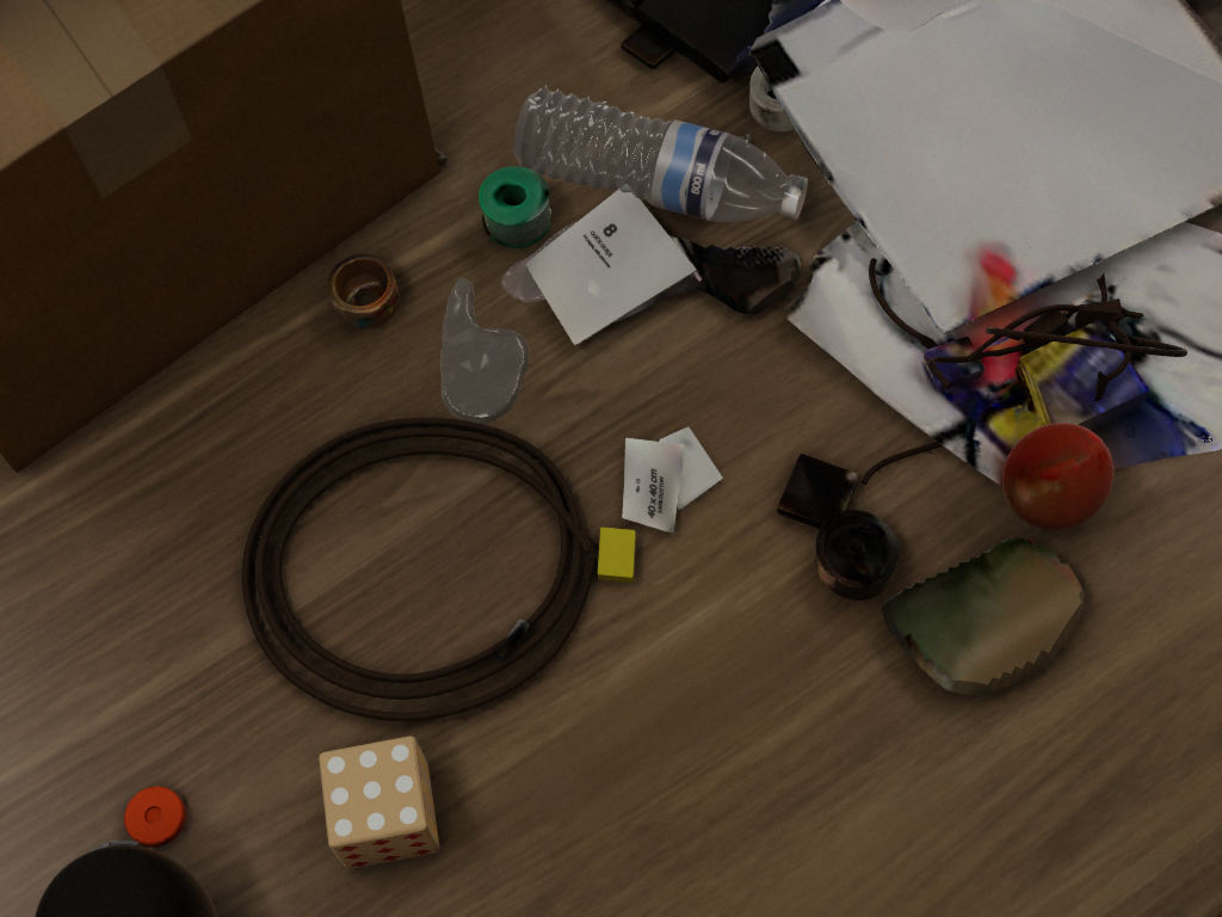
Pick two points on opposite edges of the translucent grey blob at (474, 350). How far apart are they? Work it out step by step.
Physical size ≈ 5.9 cm
Opposite edges: (442, 348), (529, 354)
Apparent size = √((529 − 442)² + (354 − 348)²) = 87 px
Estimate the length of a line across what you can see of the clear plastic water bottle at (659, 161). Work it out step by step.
Physical size ≈ 18.7 cm
Opposite edges: (516, 124), (782, 193)
Apparent size = √((782 − 516)² + (193 − 124)²) = 275 px
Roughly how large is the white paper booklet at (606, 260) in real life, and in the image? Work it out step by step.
Physical size ≈ 9.4 cm
Opposite edges: (545, 299), (662, 227)
Apparent size = √((662 − 545)² + (299 − 227)²) = 137 px
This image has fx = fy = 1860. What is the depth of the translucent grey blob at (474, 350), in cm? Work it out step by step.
Depth = focal length × physical size ÷ apparent size = 1860 × 5.9 ÷ 87 = 126.1 cm
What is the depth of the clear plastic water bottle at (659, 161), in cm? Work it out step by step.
Depth = focal length × physical size ÷ apparent size = 1860 × 18.7 ÷ 275 = 126.5 cm
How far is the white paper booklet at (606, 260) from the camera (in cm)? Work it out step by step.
Depth = focal length × physical size ÷ apparent size = 1860 × 9.4 ÷ 137 = 127.6 cm
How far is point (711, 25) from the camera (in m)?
1.348
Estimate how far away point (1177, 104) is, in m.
1.276
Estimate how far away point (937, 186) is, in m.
1.262
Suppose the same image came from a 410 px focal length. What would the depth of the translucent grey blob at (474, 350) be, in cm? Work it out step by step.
Depth = focal length × physical size ÷ apparent size = 410 × 5.9 ÷ 87 = 27.8 cm
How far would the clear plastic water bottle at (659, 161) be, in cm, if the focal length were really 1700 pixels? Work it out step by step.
Depth = focal length × physical size ÷ apparent size = 1700 × 18.7 ÷ 275 = 115.6 cm
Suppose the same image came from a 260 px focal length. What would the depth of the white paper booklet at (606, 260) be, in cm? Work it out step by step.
Depth = focal length × physical size ÷ apparent size = 260 × 9.4 ÷ 137 = 17.8 cm
